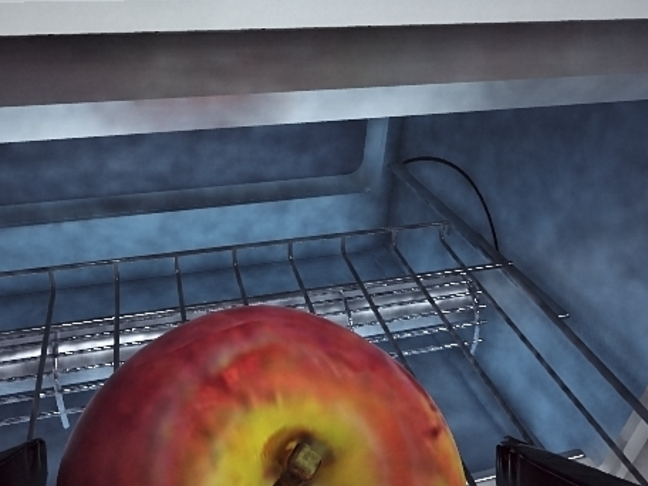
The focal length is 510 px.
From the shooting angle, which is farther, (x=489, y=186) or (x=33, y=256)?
(x=33, y=256)

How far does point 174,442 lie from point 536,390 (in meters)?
0.19

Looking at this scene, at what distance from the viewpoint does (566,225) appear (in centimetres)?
19.7

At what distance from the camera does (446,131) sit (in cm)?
26.2

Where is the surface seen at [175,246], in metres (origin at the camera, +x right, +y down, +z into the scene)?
(-0.090, 0.002, 0.295)

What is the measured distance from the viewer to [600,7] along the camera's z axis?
0.248 feet

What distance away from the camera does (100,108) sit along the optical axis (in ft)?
0.25

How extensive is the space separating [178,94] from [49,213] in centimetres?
22.9

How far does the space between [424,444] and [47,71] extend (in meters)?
0.08

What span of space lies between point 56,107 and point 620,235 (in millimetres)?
172

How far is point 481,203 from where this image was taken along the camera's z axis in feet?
0.80

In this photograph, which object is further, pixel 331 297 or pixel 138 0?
pixel 331 297

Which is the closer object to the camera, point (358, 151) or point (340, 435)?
point (340, 435)

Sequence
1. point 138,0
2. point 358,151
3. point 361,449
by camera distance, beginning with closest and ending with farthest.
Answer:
point 138,0
point 361,449
point 358,151

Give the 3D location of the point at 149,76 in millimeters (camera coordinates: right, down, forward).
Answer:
(-26, -25, 71)

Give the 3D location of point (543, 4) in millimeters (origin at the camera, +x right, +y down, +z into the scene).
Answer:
(30, -33, 73)

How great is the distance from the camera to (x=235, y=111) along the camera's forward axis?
0.279 feet

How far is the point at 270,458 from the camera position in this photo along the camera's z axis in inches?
3.14

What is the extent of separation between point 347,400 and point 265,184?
0.23 metres

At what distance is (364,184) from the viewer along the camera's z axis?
319mm

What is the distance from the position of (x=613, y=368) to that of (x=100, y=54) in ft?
0.62

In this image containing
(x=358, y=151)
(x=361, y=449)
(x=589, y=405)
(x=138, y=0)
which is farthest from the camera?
(x=358, y=151)

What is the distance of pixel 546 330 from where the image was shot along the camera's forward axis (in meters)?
0.21
